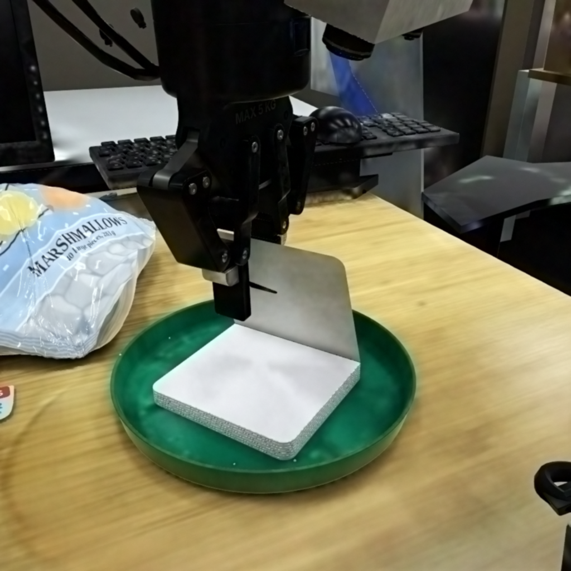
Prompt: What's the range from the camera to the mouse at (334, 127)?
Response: about 66.9 cm

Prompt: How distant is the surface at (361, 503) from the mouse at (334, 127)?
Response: about 47.9 cm

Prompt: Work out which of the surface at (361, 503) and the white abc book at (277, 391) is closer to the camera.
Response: the surface at (361, 503)

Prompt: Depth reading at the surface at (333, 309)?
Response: about 34.5 cm

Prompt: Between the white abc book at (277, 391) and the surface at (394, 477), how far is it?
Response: about 8.2 cm

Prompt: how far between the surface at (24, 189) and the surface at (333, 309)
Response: about 26.1 cm

